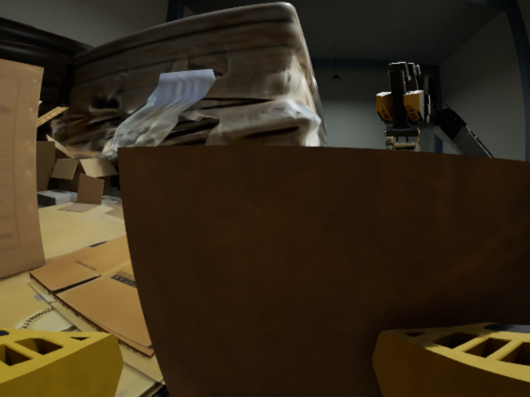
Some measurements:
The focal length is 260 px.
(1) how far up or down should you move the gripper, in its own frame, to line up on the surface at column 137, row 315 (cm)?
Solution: Down: 22.3 cm.
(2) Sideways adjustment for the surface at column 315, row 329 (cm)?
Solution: Right: 2.7 cm.
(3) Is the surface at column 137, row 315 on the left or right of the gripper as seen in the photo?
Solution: Left.
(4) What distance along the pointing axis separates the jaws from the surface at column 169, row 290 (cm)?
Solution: 7.5 cm.
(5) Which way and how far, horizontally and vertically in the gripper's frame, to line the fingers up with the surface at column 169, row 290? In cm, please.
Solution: Left: 4.6 cm, down: 1.8 cm.
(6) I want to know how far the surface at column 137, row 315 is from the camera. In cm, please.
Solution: 40.3 cm.
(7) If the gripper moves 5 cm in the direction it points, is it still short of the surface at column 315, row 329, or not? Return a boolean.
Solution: False
